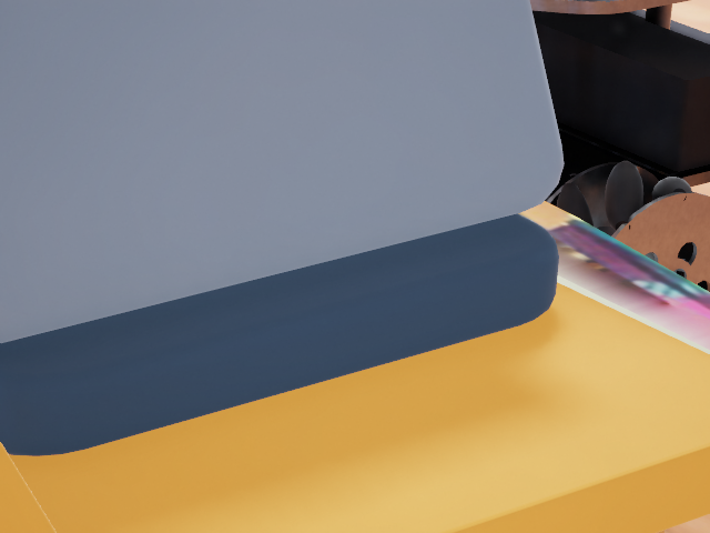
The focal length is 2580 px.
[request] How far off is the surface at (565, 471) from whoever took this picture? Report lengths in cm. Roughly is fine. Format: JSON
[reply] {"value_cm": 104}
[request] If I'm looking through this camera, how far away is the surface at (273, 382)? Report lengths in cm. Roughly is fine. Format: JSON
[reply] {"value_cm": 108}
[request] Work out how far the surface at (391, 382) is from the camera's viewpoint. Report lengths in cm. Roughly is fine. Format: JSON
[reply] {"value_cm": 111}
[request] What depth does the camera see the surface at (182, 235) at? Report lengths in cm. Roughly is fine. Format: JSON
[reply] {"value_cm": 105}
[request] distance camera the surface at (389, 424)
Report lengths in cm. Roughly is fine. Format: JSON
[reply] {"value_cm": 107}
[request] Find the depth of the surface at (559, 454). Report lengths in cm. Roughly is fine. Format: JSON
[reply] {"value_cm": 105}
[request] Judging from the image, how far is the surface at (273, 382) from the surface at (559, 454)? Report lengths in cm. Roughly is fine. Format: JSON
[reply] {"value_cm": 12}
